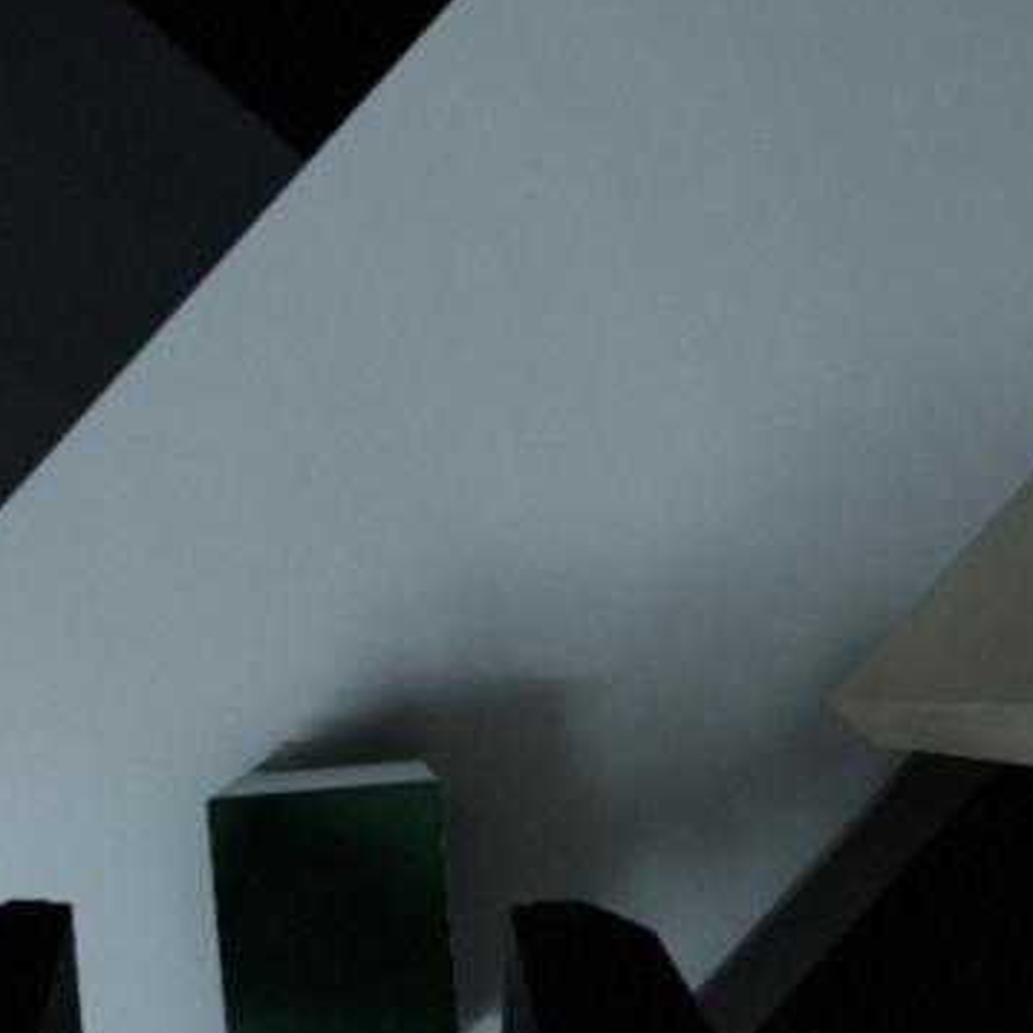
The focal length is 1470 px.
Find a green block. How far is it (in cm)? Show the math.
Pixel: (313, 999)
Edges: (219, 962), (452, 942)
Size in the image = √((452 - 219)² + (962 - 942)²) = 234 px
Real size ≈ 2.5 cm
Distance = focal length · real size / size in the image = 1470 · 2.5 / 234 = 15.7 cm
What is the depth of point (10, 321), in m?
0.76
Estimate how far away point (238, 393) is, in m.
0.20
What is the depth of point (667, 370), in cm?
19.6
